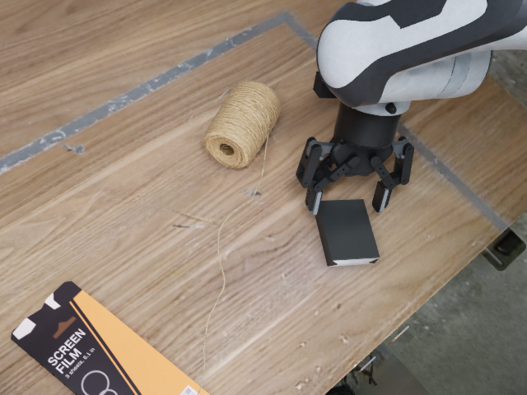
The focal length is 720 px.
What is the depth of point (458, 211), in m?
1.027
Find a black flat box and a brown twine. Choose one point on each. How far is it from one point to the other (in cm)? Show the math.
Black flat box: pixel (343, 225), depth ~ 94.1 cm
Brown twine: pixel (242, 124), depth ~ 91.9 cm
Offset in the image plane ~ 18.5 cm
Depth offset = 94.1 - 91.9 = 2.2 cm
Straight-line distance = sqrt(offset in the image plane**2 + depth offset**2) = sqrt(18.5**2 + 2.2**2) = 18.6 cm
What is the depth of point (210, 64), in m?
1.053
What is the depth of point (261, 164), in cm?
98.4
